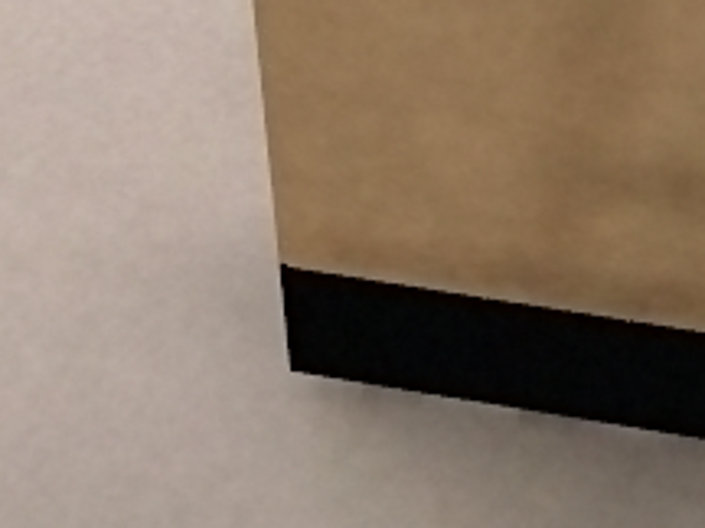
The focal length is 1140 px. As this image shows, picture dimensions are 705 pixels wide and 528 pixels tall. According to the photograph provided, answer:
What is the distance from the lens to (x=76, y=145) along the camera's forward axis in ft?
5.31

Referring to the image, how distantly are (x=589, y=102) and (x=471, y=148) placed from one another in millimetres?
123

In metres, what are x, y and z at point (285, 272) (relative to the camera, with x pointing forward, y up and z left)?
(1.231, -0.007, 0.070)

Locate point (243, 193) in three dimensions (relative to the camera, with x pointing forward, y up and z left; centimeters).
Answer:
(156.1, 9.7, 14.7)

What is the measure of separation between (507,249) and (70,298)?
612 mm

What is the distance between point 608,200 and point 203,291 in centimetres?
61.1

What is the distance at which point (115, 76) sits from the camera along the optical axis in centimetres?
169.8

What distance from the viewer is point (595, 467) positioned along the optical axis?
131.5cm

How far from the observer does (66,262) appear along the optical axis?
1.50 metres

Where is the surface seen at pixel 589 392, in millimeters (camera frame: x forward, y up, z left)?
(1301, -145, -269)

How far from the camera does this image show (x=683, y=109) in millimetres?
923

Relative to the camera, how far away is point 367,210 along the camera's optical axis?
1.12 m

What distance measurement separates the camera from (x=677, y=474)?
130.8 centimetres

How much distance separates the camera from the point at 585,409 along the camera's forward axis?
4.366ft

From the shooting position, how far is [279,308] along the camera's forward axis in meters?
1.45
